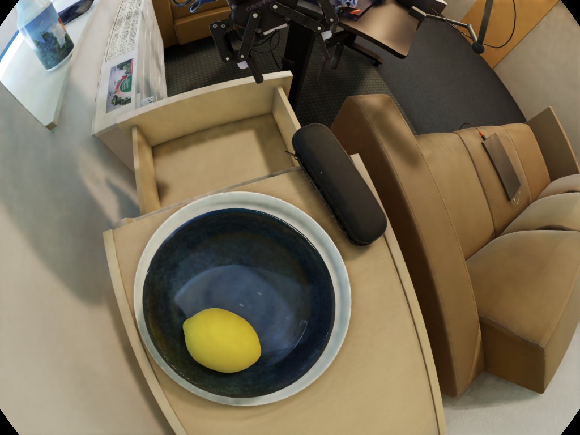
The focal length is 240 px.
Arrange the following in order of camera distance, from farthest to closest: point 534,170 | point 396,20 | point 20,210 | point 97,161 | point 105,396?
point 534,170
point 396,20
point 97,161
point 105,396
point 20,210

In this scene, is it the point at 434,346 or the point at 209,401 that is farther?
the point at 434,346

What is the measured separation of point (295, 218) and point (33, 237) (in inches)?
14.92

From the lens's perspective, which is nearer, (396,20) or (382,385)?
(382,385)

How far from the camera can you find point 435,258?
0.372 m

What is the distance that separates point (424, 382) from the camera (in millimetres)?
275

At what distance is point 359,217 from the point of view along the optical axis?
28.5 cm

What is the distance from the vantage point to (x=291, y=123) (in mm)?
460

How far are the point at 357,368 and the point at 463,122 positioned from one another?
2.064m

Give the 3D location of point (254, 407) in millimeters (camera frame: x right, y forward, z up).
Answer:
(-46, 239, -245)

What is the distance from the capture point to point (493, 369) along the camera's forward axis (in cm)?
31.4

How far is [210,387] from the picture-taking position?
18.0 centimetres

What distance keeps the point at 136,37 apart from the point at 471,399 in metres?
1.365

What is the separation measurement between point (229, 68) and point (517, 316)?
170.6 cm

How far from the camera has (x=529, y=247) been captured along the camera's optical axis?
1.556 feet

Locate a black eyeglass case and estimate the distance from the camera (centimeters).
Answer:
[347,207], 28.6 centimeters

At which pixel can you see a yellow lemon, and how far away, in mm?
(213, 349), 183 mm

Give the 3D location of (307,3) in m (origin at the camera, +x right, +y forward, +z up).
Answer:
(0.047, 0.455, 0.567)

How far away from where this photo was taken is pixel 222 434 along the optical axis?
0.220m
